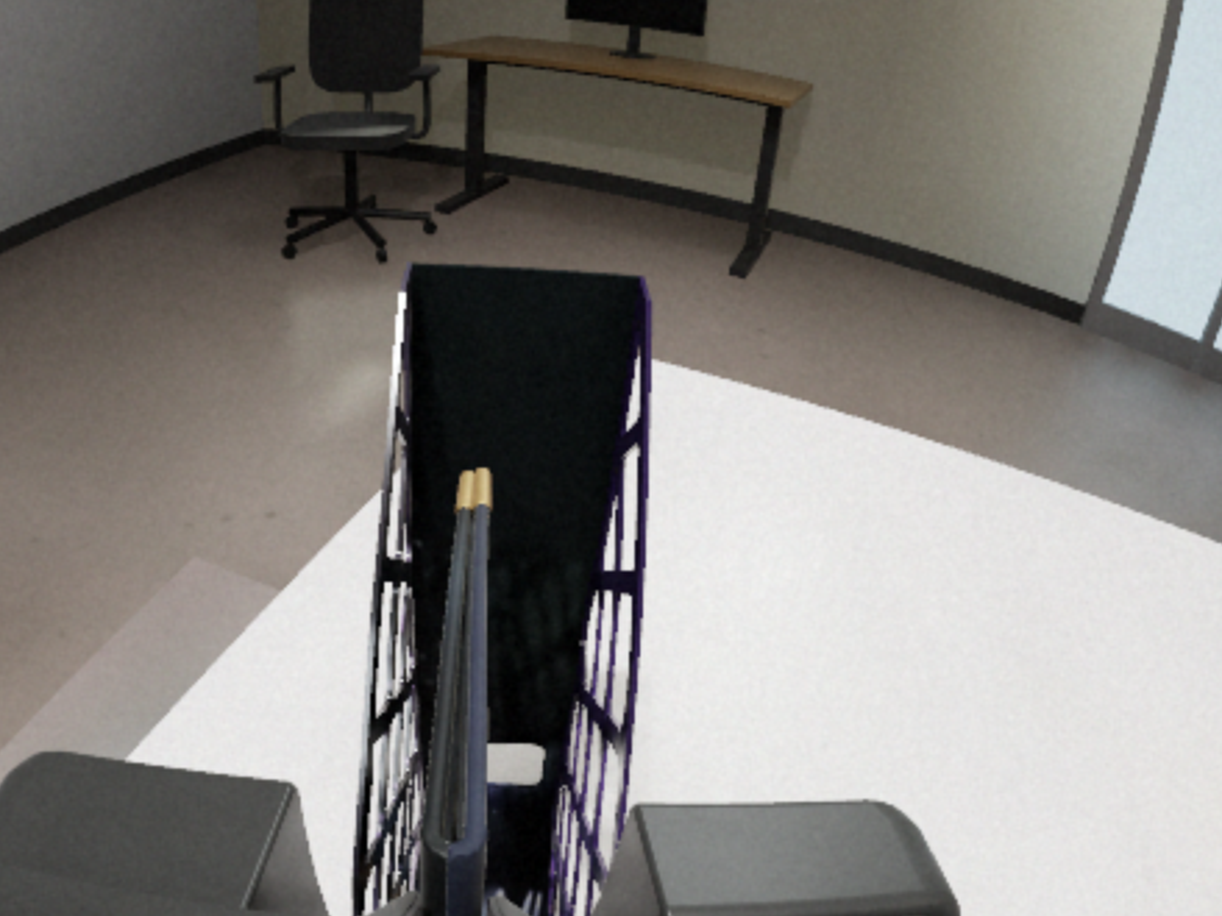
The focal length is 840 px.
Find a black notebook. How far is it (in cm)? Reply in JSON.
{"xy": [463, 647], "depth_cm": 18.8}
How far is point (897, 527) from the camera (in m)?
0.647
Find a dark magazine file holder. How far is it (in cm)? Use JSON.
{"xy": [480, 366], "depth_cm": 27.3}
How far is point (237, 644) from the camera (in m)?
0.526
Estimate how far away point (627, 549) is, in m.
0.614
